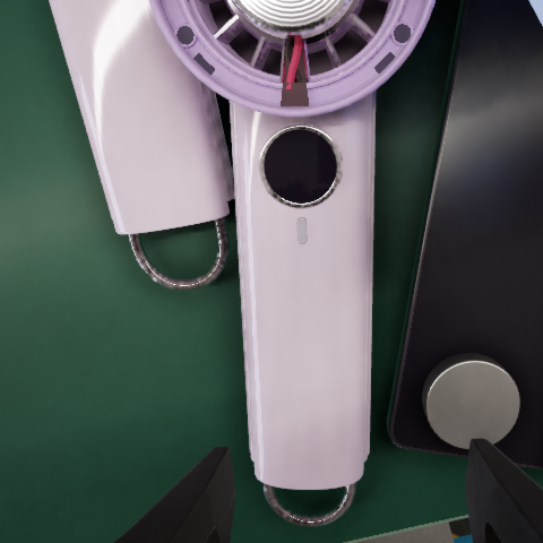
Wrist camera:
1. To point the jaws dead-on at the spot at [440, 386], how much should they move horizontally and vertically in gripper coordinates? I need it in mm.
The gripper should go 30 millimetres right and 25 millimetres down.
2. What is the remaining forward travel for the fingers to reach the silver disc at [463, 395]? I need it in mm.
Roughly 60 millimetres.
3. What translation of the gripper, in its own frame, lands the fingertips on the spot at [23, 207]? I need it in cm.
The fingertips will meet the spot at [23, 207] after a gripper-frame move of 11.0 centimetres left, 2.3 centimetres up and 9.2 centimetres forward.
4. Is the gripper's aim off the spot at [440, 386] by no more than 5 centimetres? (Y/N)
Y.
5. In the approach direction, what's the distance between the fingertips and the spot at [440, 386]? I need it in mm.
Roughly 61 millimetres.
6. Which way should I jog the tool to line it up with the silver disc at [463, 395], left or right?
Should be right.
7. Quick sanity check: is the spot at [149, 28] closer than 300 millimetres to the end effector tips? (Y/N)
Y.
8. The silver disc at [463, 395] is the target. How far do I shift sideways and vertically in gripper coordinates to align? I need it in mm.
It's 38 millimetres right and 28 millimetres down.
